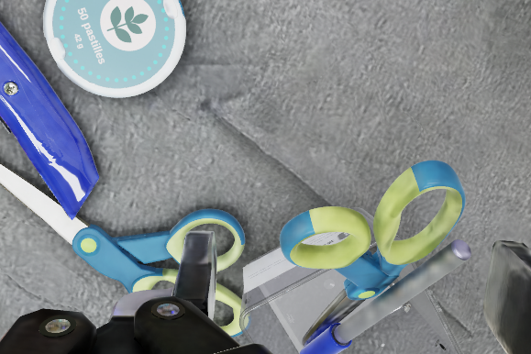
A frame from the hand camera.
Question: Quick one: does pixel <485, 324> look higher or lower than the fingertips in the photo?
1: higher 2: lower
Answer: 2

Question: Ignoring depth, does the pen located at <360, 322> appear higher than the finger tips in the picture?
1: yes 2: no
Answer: 2

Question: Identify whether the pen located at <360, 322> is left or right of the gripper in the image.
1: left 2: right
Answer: 2

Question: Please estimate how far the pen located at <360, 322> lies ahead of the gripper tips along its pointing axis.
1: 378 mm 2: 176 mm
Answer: 2

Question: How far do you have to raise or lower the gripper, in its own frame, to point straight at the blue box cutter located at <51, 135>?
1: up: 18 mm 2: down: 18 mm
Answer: 2

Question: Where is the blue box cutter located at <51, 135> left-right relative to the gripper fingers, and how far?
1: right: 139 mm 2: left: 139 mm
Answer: 2

